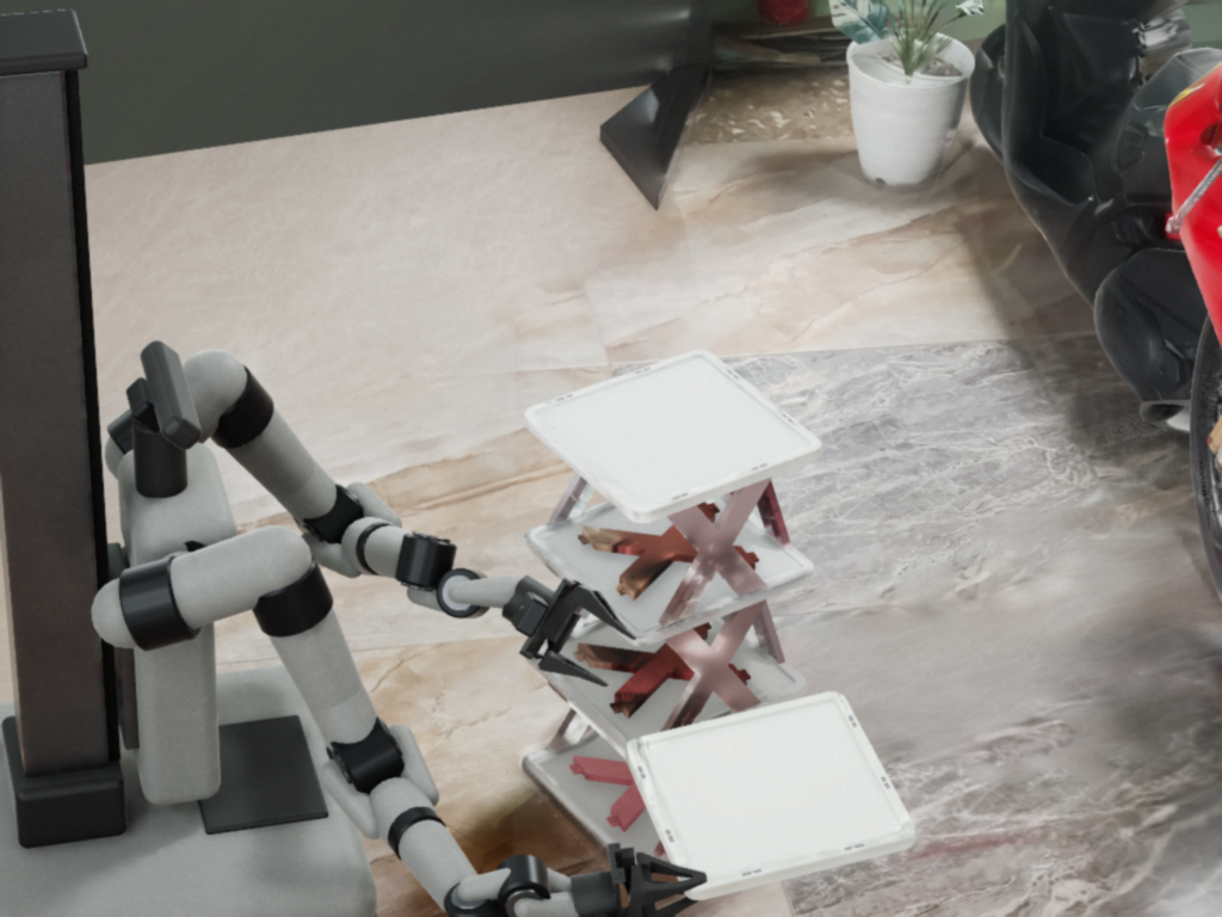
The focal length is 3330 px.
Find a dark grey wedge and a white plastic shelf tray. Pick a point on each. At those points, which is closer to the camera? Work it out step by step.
Dark grey wedge: pixel (654, 190), depth ~ 566.9 cm
White plastic shelf tray: pixel (824, 789), depth ~ 372.5 cm
Depths: 372.5 < 566.9
Answer: white plastic shelf tray
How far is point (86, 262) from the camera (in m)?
3.59
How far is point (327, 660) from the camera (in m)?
3.74
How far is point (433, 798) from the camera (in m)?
3.77
